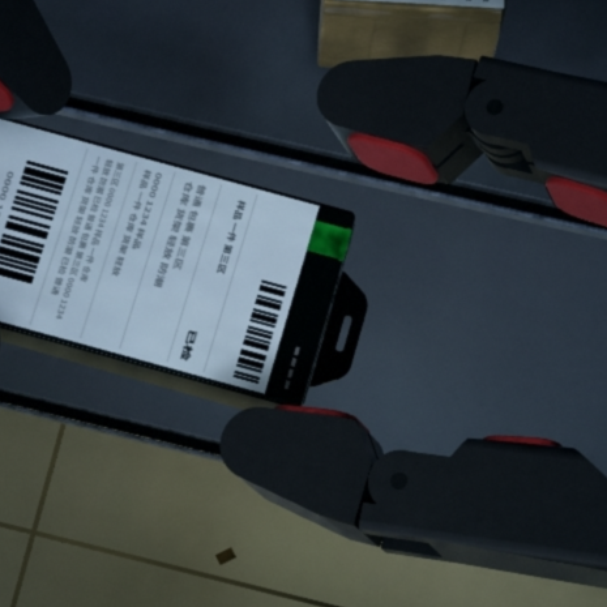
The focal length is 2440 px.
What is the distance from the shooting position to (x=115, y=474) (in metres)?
1.859

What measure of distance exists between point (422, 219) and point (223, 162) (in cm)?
14.9

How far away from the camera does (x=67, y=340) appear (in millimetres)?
878

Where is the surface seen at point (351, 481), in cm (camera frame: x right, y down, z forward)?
(1.6, 5.9, 81.1)

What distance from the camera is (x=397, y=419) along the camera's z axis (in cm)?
170.8

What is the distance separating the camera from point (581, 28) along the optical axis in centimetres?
128.9

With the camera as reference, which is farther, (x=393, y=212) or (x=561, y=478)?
(x=393, y=212)

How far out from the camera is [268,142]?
1273mm

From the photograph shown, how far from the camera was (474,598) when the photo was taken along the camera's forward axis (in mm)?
1839

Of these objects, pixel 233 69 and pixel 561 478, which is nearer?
pixel 561 478

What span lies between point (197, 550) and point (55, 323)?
3.222 ft

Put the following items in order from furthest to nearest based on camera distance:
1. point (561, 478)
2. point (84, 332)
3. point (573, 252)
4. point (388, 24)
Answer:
1. point (573, 252)
2. point (388, 24)
3. point (84, 332)
4. point (561, 478)

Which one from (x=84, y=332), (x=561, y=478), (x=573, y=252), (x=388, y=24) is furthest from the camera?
(x=573, y=252)

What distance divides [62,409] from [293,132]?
50.4cm

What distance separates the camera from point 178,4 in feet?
4.224

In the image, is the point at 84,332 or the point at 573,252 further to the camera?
the point at 573,252

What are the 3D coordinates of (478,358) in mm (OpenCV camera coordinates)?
(123, 39, 1720)

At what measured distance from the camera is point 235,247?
0.892 m

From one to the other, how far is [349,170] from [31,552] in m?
0.666

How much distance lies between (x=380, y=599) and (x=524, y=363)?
0.237 meters

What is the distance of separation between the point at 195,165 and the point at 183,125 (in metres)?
0.475

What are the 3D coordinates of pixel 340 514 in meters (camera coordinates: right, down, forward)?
(0.012, 0.070, 0.809)

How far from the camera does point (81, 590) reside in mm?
1836
